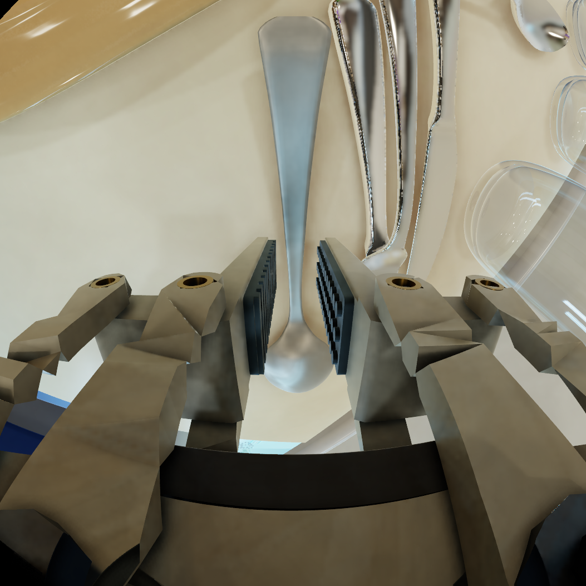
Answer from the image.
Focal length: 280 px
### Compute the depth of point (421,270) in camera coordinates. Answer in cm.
I'd say 14.8 centimetres.

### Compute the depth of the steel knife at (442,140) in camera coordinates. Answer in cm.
I'd say 9.3 centimetres.

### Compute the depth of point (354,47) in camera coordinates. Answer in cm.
I'd say 6.9 centimetres.

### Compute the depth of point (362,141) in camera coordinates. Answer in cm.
I'd say 9.3 centimetres.

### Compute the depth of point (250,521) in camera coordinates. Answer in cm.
I'd say 1.4 centimetres.

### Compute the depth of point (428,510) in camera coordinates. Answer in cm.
I'd say 1.4 centimetres.

